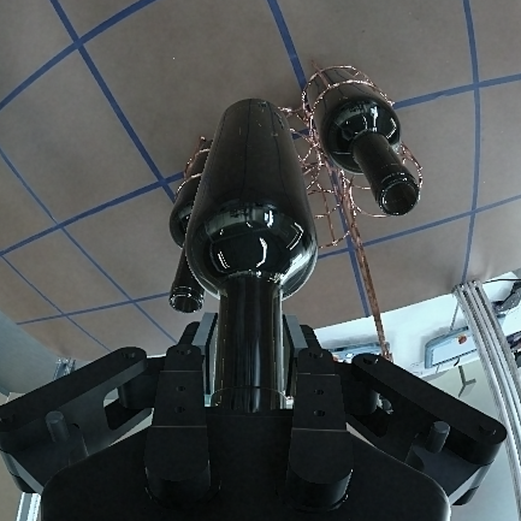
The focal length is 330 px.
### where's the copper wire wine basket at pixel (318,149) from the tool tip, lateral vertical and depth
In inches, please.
right 2.6, up 4.2, forward 7.4

